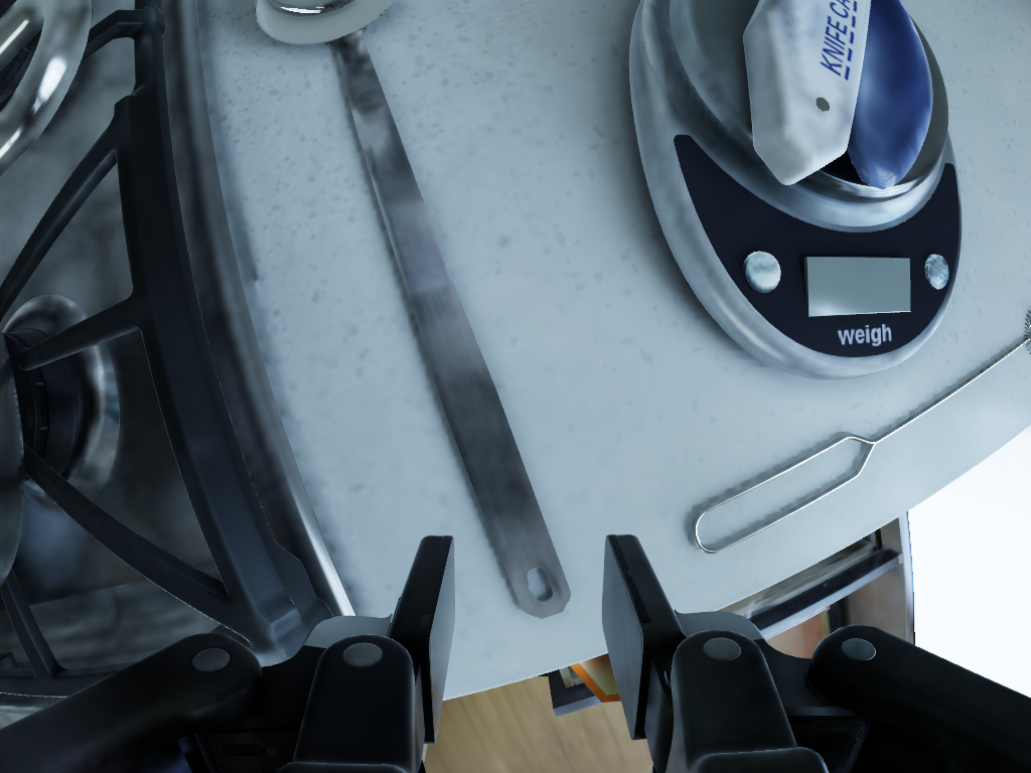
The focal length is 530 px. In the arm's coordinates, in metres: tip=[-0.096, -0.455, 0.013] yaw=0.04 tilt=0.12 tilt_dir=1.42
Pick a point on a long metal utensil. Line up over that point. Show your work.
Long metal utensil: at (485, 459)
Spot straight below the gripper: (518, 490)
Gap right in the image ≈ -0.012 m
Gap up in the image ≈ 0.010 m
Image right, in the arm's axes = (cos(yaw), sin(yaw)) = (cos(0.04), sin(0.04)) = (0.999, 0.040)
Image up, in the arm's axes = (-sin(yaw), cos(yaw)) = (-0.040, 0.999)
Move = gap right · image right + gap up · image up = -0.012 · (0.999, 0.040) + 0.010 · (-0.040, 0.999) = (-0.012, 0.010) m
Goal = tip + move = (-0.096, -0.455) + (-0.012, 0.010) = (-0.108, -0.445) m
Length of the move = √((-0.012)² + 0.010²) = 0.016 m
Already lined up (within 0.02 m)? 0.016 < 0.02, so yes
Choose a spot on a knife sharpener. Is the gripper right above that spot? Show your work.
Knife sharpener: at (877, 104)
Spot straight below the gripper: (518, 490)
Gap right in the image ≈ 0.119 m
Gap up in the image ≈ 0.133 m
Image right, in the arm's axes = (cos(yaw), sin(yaw)) = (cos(0.04), sin(0.04)) = (0.999, 0.040)
Image up, in the arm's axes = (-sin(yaw), cos(yaw)) = (-0.040, 0.999)
Move = gap right · image right + gap up · image up = 0.119 · (0.999, 0.040) + 0.133 · (-0.040, 0.999) = (0.114, 0.138) m
Goal = tip + move = (-0.096, -0.455) + (0.114, 0.138) = (0.018, -0.317) m
Length of the move = √(0.114² + 0.138²) = 0.179 m
Lined up (within 0.02 m)? 0.179 ≥ 0.02, so no
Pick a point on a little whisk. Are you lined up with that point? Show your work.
Little whisk: at (848, 478)
Spot straight below the gripper: (518, 490)
Gap right in the image ≈ 0.138 m
Gap up in the image ≈ -0.003 m
Image right, in the arm's axes = (cos(yaw), sin(yaw)) = (cos(0.04), sin(0.04)) = (0.999, 0.040)
Image up, in the arm's axes = (-sin(yaw), cos(yaw)) = (-0.040, 0.999)
Move = gap right · image right + gap up · image up = 0.138 · (0.999, 0.040) + (-0.003) · (-0.040, 0.999) = (0.138, 0.003) m
Goal = tip + move = (-0.096, -0.455) + (0.138, 0.003) = (0.042, -0.452) m
Length of the move = √(0.138² + 0.003²) = 0.138 m
Lined up (within 0.02 m)? 0.138 ≥ 0.02, so no
